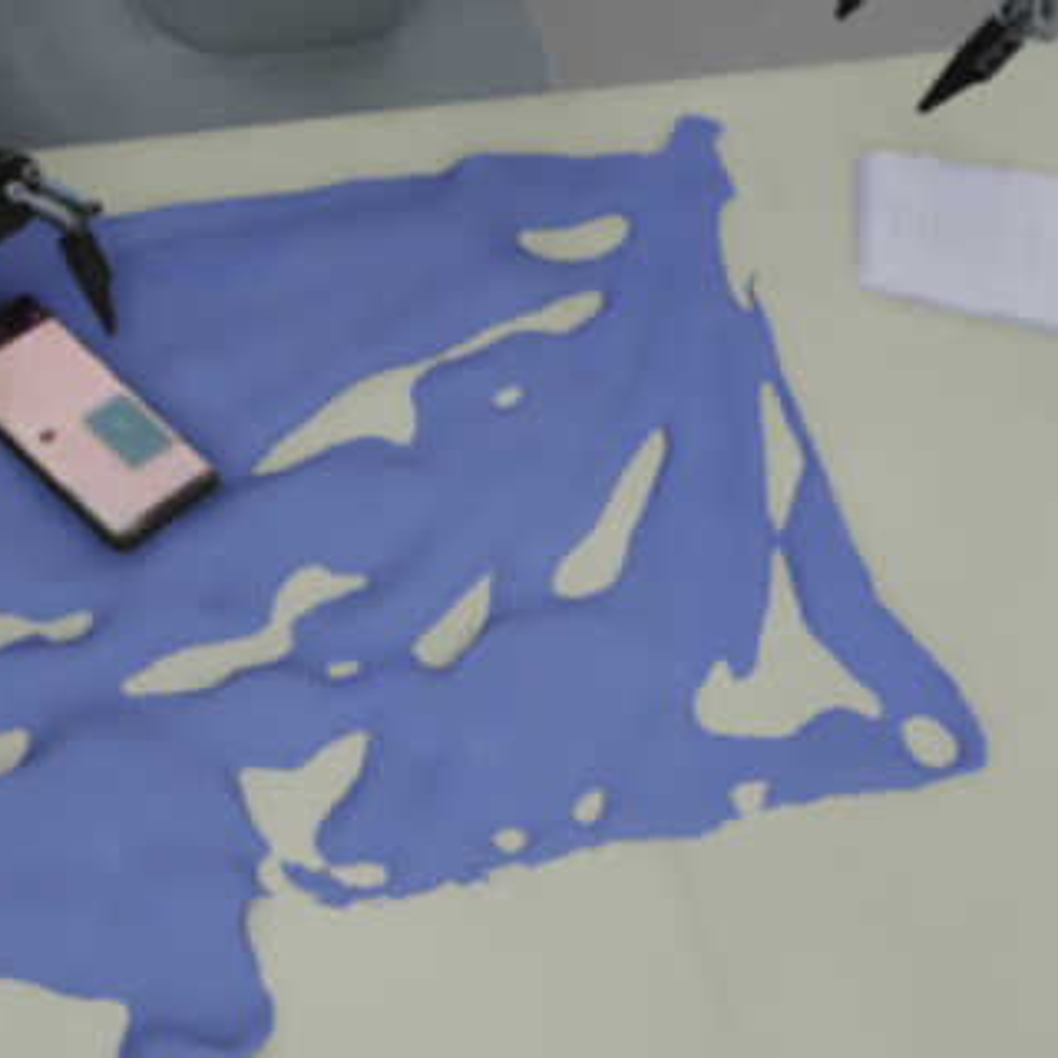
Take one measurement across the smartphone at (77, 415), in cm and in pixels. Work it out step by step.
Real span ~ 7.5 cm
Edge pixels: (26, 467), (118, 375)
Span in the image = sqrt((118 - 26)**2 + (467 - 375)**2) = 130 px
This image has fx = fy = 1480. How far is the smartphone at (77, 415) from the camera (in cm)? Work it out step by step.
Distance = focal length * real span / span in the image = 1480 * 7.5 / 130 = 85.4 cm
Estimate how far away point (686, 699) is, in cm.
84.3
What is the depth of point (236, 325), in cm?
88.6
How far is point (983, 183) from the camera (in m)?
1.107
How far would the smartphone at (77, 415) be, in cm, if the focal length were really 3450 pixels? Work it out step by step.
Distance = focal length * real span / span in the image = 3450 * 7.5 / 130 = 199.0 cm
